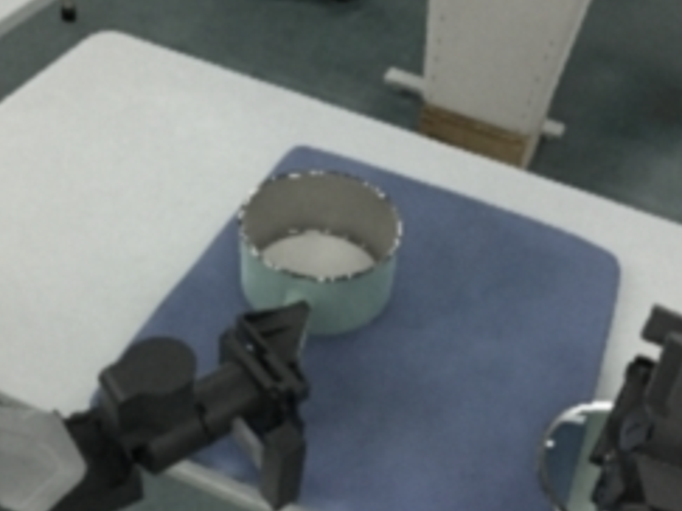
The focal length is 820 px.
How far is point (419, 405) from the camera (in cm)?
82.8
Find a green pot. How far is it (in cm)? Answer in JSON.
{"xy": [312, 228], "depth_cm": 96.9}
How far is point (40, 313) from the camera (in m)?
0.86
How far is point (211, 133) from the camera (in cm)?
109.7
